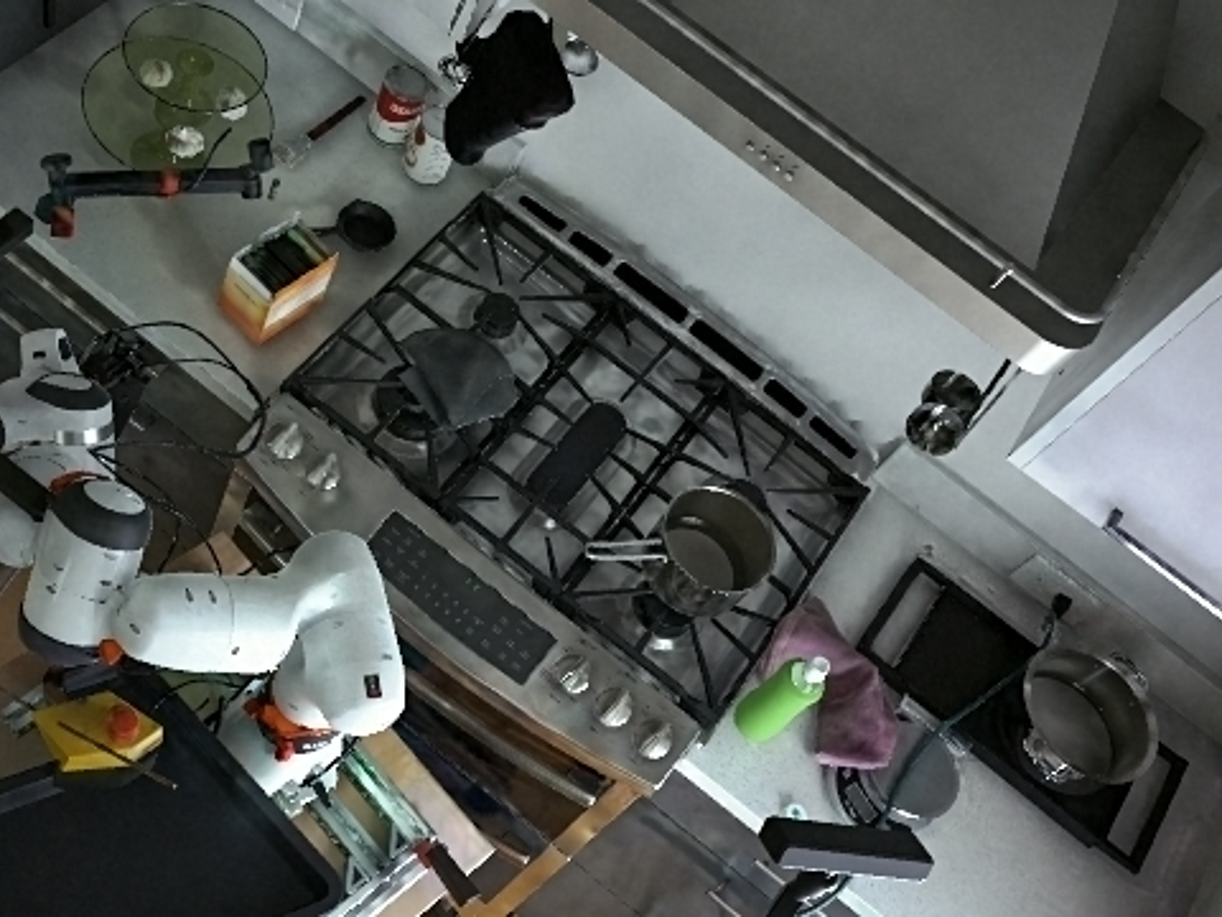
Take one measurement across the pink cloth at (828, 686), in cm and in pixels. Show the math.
Actual size: about 24.4 cm
Opposite edges: (781, 621), (885, 766)
Apparent size = sqrt((885 - 781)^2 + (766 - 621)^2) = 178 px
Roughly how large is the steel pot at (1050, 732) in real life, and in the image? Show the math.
Actual size: about 22.4 cm
Opposite edges: (1000, 718), (1155, 718)
Apparent size = 1155 - 1000 = 155 px
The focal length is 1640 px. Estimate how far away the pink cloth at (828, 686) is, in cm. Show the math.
Depth = focal length * actual size / apparent size = 1640 * 24.4 / 178 = 224.8 cm
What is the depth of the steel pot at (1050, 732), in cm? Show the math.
Depth = focal length * actual size / apparent size = 1640 * 22.4 / 155 = 237.0 cm
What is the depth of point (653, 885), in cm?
260.1
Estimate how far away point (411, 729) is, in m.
2.614
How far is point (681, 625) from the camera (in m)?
2.367
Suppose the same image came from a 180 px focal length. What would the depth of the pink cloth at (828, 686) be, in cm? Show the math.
Depth = focal length * actual size / apparent size = 180 * 24.4 / 178 = 24.7 cm
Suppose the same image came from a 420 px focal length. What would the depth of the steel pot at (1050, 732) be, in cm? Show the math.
Depth = focal length * actual size / apparent size = 420 * 22.4 / 155 = 60.7 cm
